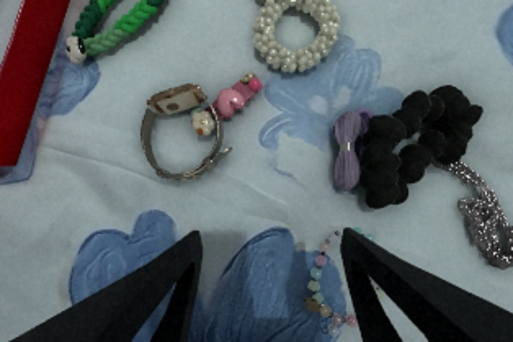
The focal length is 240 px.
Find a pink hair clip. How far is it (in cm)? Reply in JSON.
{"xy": [250, 87], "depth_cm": 17.7}
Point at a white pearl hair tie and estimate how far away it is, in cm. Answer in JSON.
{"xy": [330, 15], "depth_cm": 16.9}
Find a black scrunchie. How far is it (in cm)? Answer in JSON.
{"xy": [441, 107], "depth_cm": 15.3}
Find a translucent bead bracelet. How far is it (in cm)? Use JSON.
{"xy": [324, 310], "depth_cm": 17.2}
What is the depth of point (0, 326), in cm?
17.0
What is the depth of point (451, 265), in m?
0.18
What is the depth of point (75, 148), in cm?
18.3
